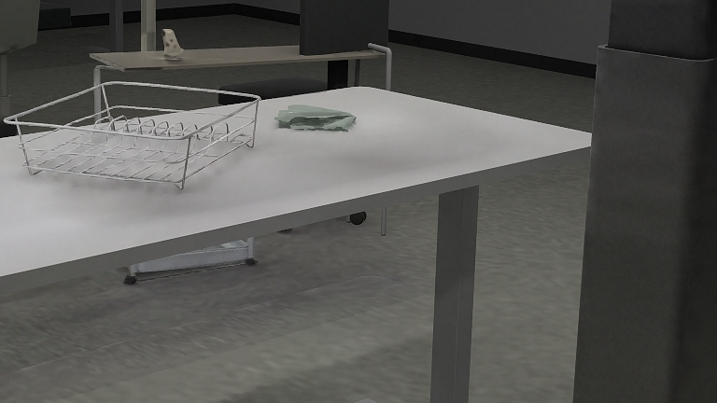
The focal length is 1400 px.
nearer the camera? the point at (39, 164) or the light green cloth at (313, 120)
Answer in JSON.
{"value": "point at (39, 164)"}
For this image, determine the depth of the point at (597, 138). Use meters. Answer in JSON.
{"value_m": 1.75}
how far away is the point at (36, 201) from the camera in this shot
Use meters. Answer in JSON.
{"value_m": 2.09}
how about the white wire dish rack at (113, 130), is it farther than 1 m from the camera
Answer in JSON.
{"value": true}
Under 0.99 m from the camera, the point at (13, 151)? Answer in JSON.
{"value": false}
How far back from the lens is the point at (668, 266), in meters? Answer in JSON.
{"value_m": 1.71}
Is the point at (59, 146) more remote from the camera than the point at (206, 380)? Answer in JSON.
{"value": false}
